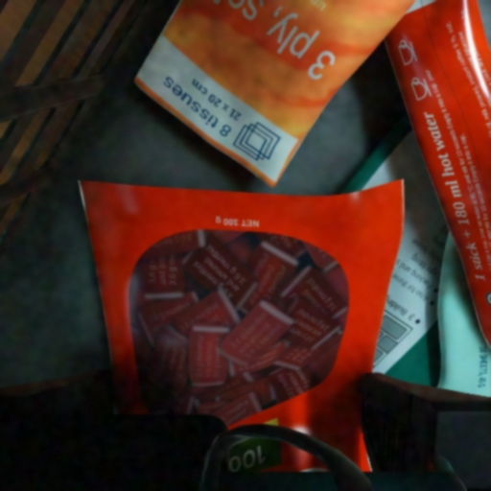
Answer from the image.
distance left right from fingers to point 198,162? Left: 1.3 centimetres
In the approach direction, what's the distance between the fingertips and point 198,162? Around 0.9 centimetres
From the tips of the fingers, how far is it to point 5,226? Around 11.9 centimetres
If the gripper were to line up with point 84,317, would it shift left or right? Left
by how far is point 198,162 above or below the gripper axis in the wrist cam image Up: 8.4 centimetres
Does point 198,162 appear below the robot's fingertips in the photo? No
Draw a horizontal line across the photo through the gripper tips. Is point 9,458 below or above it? Below
